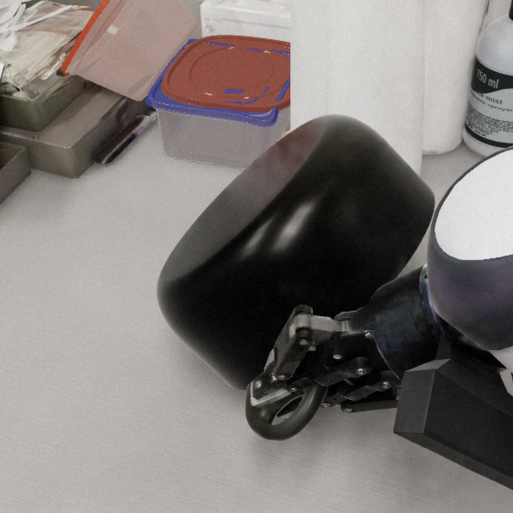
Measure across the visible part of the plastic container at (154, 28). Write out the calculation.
Real span ≈ 9.6 cm
Edge pixels: (97, 19), (166, 65)
Span in the image = √((166 - 97)² + (65 - 19)²) = 83 px
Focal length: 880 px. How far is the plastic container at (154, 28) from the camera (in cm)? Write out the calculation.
Distance from the camera = focal length · real span / span in the image = 880 · 9.6 / 83 = 101.8 cm
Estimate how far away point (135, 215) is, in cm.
99.9
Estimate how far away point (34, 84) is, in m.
1.07
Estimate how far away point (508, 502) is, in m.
0.70
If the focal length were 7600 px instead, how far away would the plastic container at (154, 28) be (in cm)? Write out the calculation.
Distance from the camera = focal length · real span / span in the image = 7600 · 9.6 / 83 = 879.0 cm
